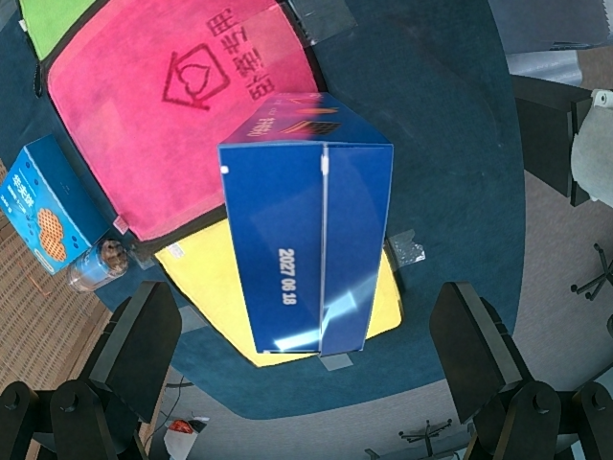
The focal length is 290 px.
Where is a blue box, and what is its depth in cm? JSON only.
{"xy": [327, 173], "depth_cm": 8.0}
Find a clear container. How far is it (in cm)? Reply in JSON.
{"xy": [101, 266], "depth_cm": 30.6}
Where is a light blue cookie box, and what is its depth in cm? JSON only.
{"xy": [66, 222], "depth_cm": 27.7}
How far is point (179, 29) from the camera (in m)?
0.219
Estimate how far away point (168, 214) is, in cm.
32.9
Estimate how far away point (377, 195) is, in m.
0.086
